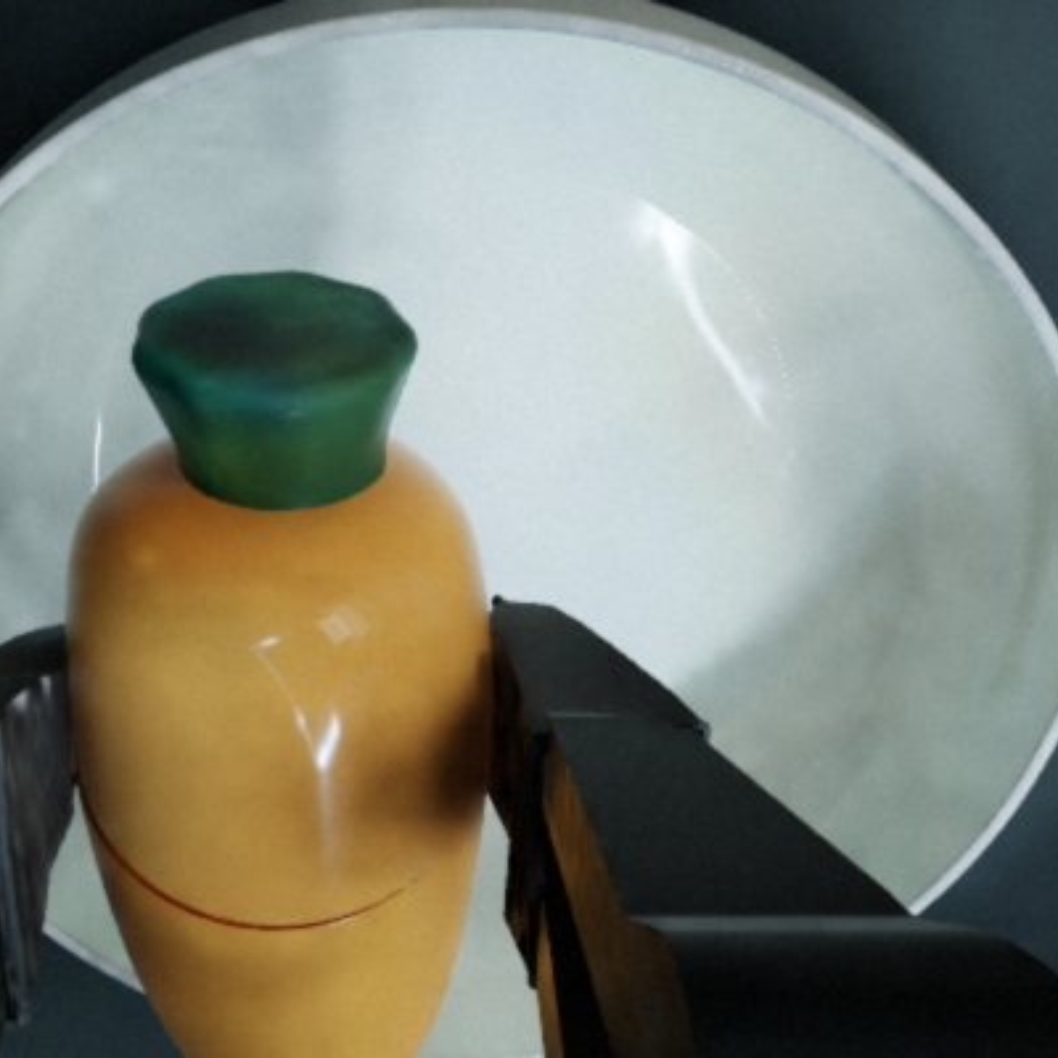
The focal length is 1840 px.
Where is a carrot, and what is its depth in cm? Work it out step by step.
Pixel: (310, 696)
Opposite edges: (69, 676), (491, 657)
Apparent span = sqrt((491 - 69)^2 + (676 - 657)^2) = 422 px
Real span ≈ 3.3 cm
Distance = focal length * real span / apparent span = 1840 * 3.3 / 422 = 14.4 cm
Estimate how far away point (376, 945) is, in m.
0.148
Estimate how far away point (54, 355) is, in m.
0.187
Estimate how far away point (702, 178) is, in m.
0.181
